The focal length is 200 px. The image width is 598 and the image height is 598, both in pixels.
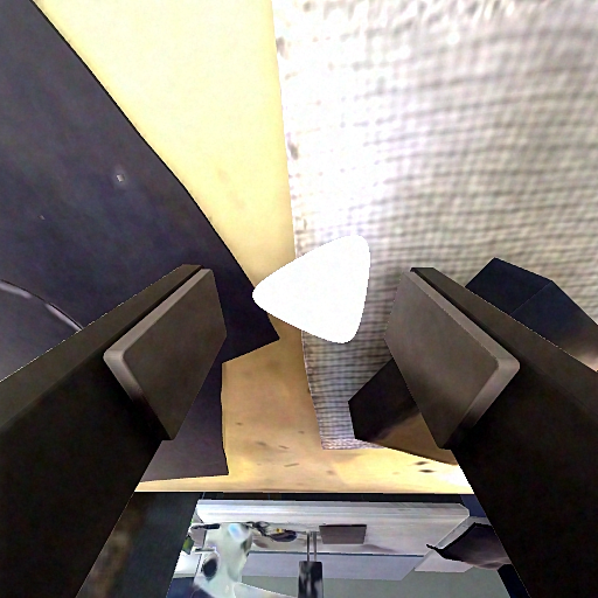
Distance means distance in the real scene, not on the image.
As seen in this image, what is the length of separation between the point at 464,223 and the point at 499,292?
0.085 ft

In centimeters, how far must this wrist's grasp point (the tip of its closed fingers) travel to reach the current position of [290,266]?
1.6

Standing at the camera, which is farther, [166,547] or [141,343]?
[166,547]

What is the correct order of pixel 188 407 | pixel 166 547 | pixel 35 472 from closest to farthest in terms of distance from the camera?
1. pixel 35 472
2. pixel 188 407
3. pixel 166 547

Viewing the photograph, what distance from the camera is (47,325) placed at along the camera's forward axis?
96 millimetres

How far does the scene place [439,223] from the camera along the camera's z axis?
0.225 feet

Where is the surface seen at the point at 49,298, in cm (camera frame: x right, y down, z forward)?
(-10.9, 0.0, 8.8)

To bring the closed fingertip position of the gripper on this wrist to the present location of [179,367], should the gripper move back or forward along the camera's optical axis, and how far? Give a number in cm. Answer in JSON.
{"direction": "back", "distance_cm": 2.2}

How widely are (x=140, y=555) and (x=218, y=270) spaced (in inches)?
14.46

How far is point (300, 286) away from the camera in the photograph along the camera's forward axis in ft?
0.248

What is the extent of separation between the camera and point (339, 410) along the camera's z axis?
0.124 metres

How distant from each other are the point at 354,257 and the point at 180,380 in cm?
6.2

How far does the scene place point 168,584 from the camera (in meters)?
0.267

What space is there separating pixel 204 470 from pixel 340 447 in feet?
0.390

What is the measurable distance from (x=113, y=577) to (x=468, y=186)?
414 mm

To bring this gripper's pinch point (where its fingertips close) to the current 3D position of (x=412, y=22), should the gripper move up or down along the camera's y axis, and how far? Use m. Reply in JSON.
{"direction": "up", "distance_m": 0.066}

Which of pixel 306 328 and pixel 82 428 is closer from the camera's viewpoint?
pixel 82 428

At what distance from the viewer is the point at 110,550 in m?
0.210

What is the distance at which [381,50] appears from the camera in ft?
0.162

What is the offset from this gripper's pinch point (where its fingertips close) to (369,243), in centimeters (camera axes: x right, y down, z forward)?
(2.3, -2.2, 0.4)

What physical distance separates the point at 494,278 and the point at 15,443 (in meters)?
0.113

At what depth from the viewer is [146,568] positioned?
0.773ft

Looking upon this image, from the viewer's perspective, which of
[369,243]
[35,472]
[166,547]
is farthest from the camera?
[166,547]

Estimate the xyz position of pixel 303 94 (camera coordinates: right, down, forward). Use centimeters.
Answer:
(0.1, -5.4, 5.3)

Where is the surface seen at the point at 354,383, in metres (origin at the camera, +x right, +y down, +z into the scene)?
(0.030, 0.046, 0.111)

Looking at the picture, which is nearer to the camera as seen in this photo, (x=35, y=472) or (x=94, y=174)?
(x=35, y=472)

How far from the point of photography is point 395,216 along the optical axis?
0.068 m
